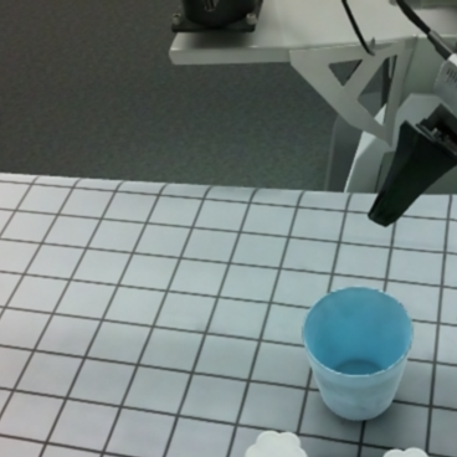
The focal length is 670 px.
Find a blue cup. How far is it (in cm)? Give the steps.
Pixel: (366, 364)
Endpoints: (343, 288), (383, 410)
Apparent size = √((383 − 343)² + (410 − 288)²) = 128 px
True size ≈ 9.5 cm
Depth = focal length × true size / apparent size = 670 × 9.5 / 128 = 49.7 cm
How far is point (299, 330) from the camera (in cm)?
56.1
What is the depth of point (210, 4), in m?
0.439
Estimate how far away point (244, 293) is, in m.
0.591
